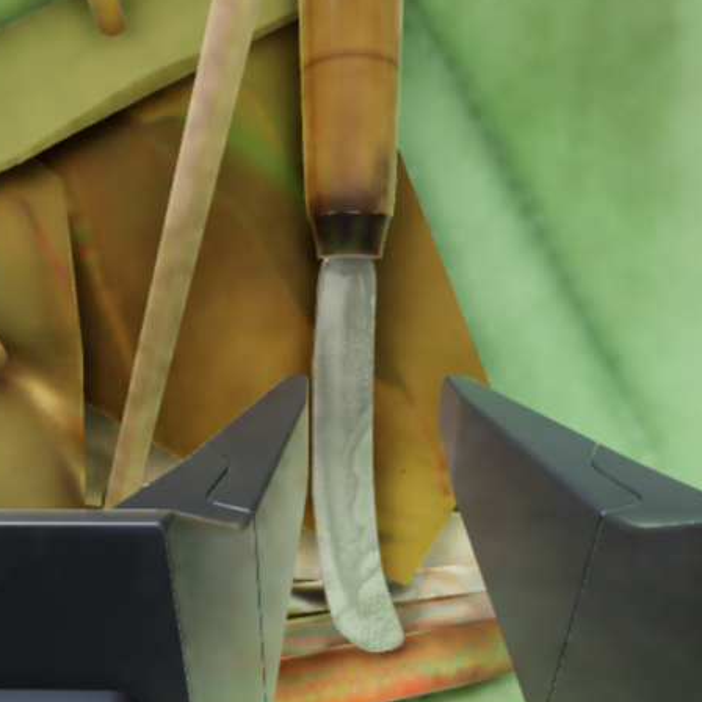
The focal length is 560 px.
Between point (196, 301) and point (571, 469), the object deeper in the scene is point (196, 301).
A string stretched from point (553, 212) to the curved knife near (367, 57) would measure 7 cm.
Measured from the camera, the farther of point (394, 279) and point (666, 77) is point (394, 279).
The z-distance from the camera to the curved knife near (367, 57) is 12 cm.
